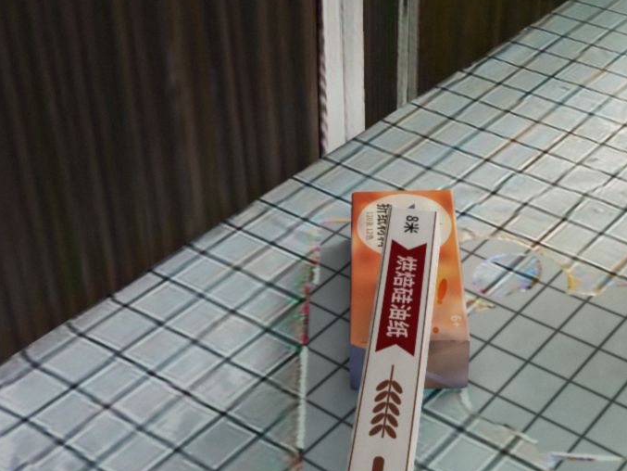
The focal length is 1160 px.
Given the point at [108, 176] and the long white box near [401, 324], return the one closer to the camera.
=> The long white box near [401, 324]
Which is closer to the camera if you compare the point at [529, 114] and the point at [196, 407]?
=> The point at [196, 407]
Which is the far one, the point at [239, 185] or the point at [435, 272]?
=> The point at [239, 185]
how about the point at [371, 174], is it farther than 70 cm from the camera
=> Yes
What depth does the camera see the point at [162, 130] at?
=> Roughly 116.0 cm
